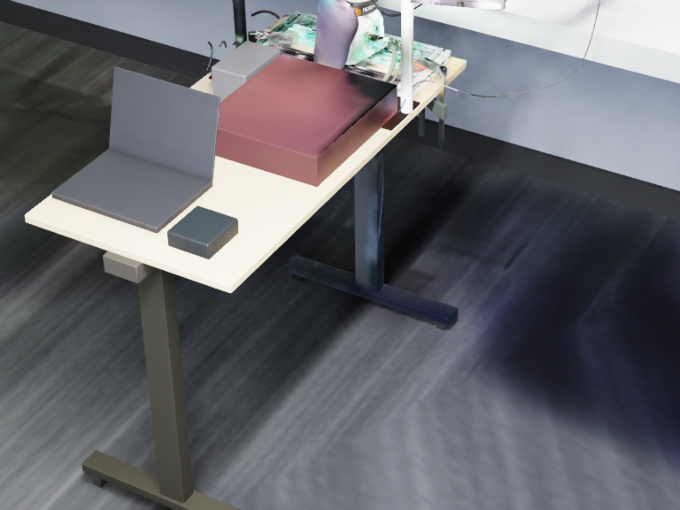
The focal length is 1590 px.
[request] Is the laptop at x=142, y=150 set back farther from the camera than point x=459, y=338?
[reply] no
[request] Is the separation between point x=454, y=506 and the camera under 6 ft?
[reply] no
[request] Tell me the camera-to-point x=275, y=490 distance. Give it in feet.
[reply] 14.5 ft
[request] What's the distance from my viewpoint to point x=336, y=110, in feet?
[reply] 13.4 ft
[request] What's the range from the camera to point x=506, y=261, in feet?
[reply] 17.2 ft
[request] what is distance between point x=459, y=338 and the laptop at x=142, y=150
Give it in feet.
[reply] 4.5 ft
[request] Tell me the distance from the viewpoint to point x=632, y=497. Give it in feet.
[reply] 14.4 ft
